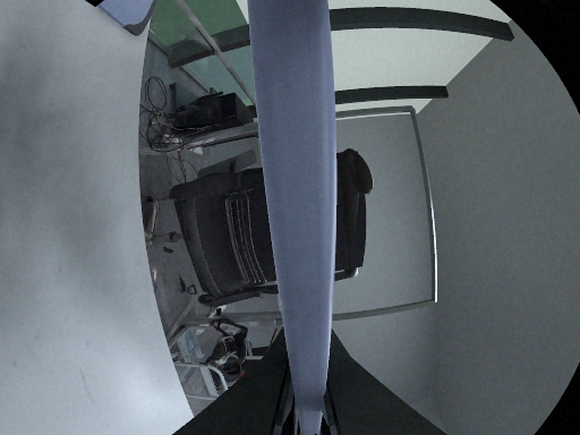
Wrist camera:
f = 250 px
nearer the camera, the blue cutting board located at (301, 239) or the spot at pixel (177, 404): The blue cutting board located at (301, 239)
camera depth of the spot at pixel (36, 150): 5 inches
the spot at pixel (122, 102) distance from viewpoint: 10 inches
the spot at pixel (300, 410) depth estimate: 2 inches
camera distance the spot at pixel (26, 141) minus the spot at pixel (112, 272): -4 inches
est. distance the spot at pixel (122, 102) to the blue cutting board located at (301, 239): 14 inches
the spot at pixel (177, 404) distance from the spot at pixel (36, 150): 14 inches
